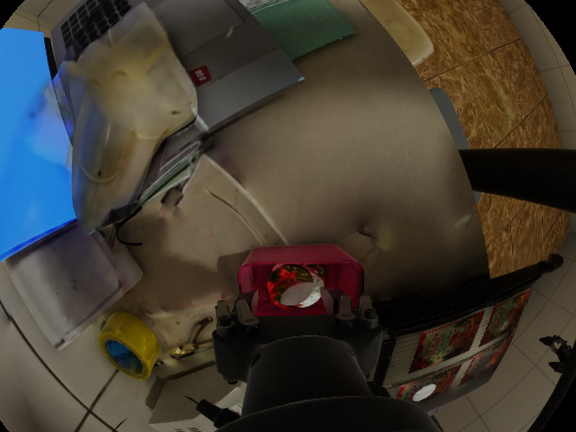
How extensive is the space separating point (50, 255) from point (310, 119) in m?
0.34

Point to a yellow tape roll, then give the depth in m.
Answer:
[131,337], 0.250 m

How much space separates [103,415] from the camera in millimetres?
174

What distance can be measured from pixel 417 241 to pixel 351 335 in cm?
23.5

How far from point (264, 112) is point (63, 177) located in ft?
0.78

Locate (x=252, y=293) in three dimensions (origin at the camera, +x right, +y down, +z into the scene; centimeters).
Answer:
(-2.9, 6.5, 18.6)

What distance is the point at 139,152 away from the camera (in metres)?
0.16

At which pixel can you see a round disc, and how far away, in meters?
(286, 281), 0.252 meters

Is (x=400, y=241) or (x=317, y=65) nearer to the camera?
(x=317, y=65)

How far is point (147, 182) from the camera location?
0.20m

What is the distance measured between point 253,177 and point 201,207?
72 millimetres

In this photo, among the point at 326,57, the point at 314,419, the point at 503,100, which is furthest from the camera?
the point at 503,100

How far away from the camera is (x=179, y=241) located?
0.27 metres

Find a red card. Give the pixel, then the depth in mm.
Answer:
(434, 338), 276 mm

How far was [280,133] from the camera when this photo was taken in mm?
252

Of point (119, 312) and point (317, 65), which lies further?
point (119, 312)

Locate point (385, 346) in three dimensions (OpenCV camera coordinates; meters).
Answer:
(0.137, 0.177, 0.267)

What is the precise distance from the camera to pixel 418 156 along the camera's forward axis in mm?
265

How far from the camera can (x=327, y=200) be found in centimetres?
26.9

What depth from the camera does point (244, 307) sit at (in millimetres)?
133
